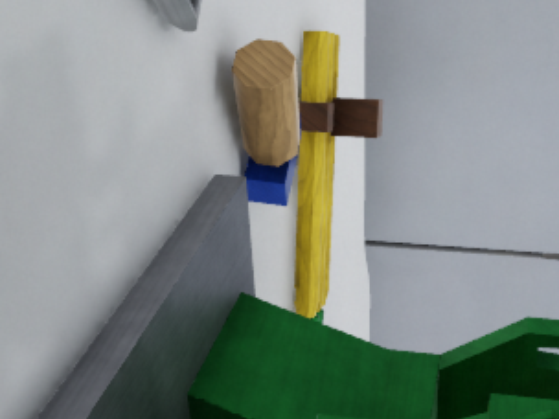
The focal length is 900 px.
Input: How long would a straight line from the surface at (46, 362) to the surface at (311, 76) be?
Output: 219 millimetres
Input: Tell me how far it is between the sheaf seen at (320, 109) and the handle seen at (269, 181).
Output: 82 millimetres
Input: Looking at this photo, what's the depth of the sheaf seen at (320, 109)?
Output: 373 millimetres
Input: I need to know which is nearer the camera, the surface at (46, 362) or the surface at (182, 166).
Output: the surface at (46, 362)
Input: If you measured from the camera, would the surface at (543, 135) or the handle seen at (269, 181) be closer?
Output: the handle seen at (269, 181)
Input: Give the depth of the surface at (311, 76) relative to the camera.
Output: 375 millimetres
